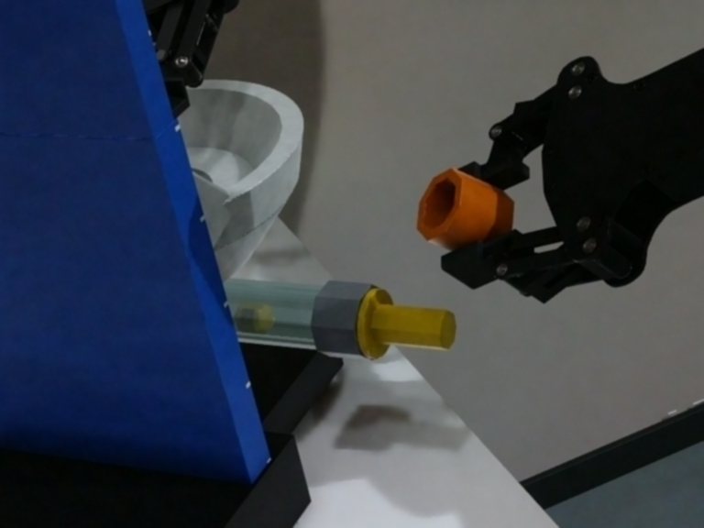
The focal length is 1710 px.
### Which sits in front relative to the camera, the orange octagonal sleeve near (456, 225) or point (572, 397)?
orange octagonal sleeve near (456, 225)

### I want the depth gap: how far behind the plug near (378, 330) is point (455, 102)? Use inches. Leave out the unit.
30.4

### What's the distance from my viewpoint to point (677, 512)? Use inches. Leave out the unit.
63.5

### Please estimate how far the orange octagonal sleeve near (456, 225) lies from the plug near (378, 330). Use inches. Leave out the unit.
2.2

